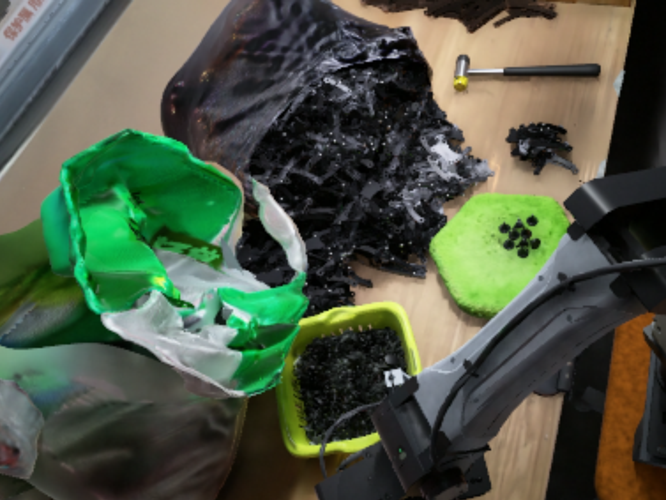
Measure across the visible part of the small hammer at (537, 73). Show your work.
Actual size ~ 22.6 cm
Endpoints: (454, 73), (600, 73)
Apparent size = 600 - 454 = 146 px
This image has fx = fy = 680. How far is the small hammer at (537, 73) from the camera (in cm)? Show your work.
Distance = focal length * actual size / apparent size = 680 * 22.6 / 146 = 105.3 cm
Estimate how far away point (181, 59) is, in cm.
118.3
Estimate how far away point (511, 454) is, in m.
0.796
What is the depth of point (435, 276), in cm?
93.5
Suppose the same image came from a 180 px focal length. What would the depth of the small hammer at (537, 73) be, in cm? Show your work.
Distance = focal length * actual size / apparent size = 180 * 22.6 / 146 = 27.9 cm
